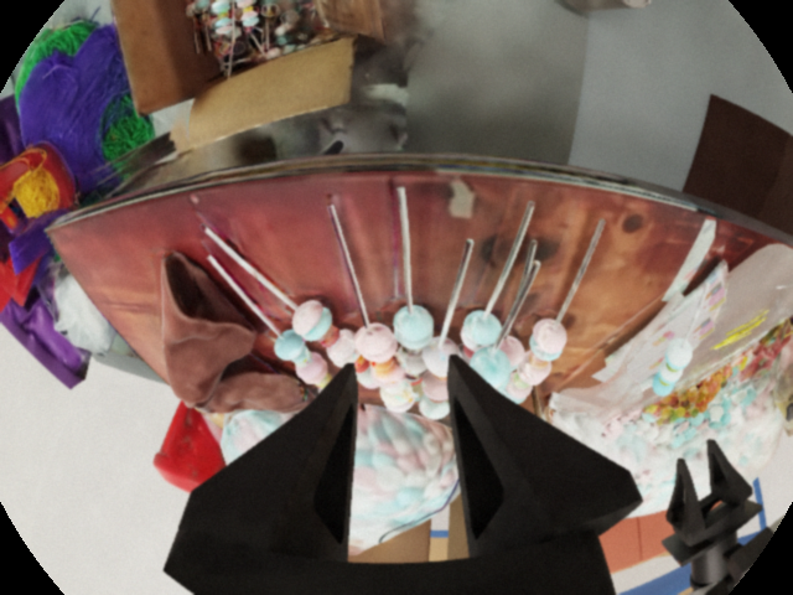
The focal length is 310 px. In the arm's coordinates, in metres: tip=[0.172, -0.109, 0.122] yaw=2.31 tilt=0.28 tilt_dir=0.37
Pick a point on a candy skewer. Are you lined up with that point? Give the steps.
Candy skewer: pixel (491, 371)
Where the gripper would land: (412, 239)
Offset right in the picture ≈ 0.052 m
Offset up in the picture ≈ -0.063 m
Picture right, in the arm's axes = (cos(yaw), sin(yaw)) = (cos(2.31), sin(2.31)) = (-0.674, 0.739)
Picture up, in the arm's axes = (-sin(yaw), cos(yaw)) = (-0.739, -0.674)
Move = offset right * picture right + offset up * picture up = 0.052 * (-0.674, 0.739) + (-0.063) * (-0.739, -0.674) = (0.012, 0.081) m
Target = tip + move = (0.172, -0.109) + (0.012, 0.081) = (0.184, -0.028) m
Distance to move = sqrt(0.012^2 + 0.081^2) = 0.082 m
Lined up (within 0.02 m)? 0.082 >= 0.02, so no
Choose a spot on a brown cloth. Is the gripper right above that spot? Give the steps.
Brown cloth: pixel (231, 376)
Where the gripper would land: (412, 239)
Offset right in the picture ≈ -0.168 m
Offset up in the picture ≈ -0.132 m
Picture right, in the arm's axes = (cos(yaw), sin(yaw)) = (cos(2.31), sin(2.31)) = (-0.674, 0.739)
Picture up, in the arm's axes = (-sin(yaw), cos(yaw)) = (-0.739, -0.674)
Move = offset right * picture right + offset up * picture up = -0.168 * (-0.674, 0.739) + (-0.132) * (-0.739, -0.674) = (0.211, -0.035) m
Target = tip + move = (0.172, -0.109) + (0.211, -0.035) = (0.383, -0.144) m
Distance to move = sqrt(0.211^2 + (-0.035)^2) = 0.214 m
Lined up (within 0.02 m)? 0.214 >= 0.02, so no
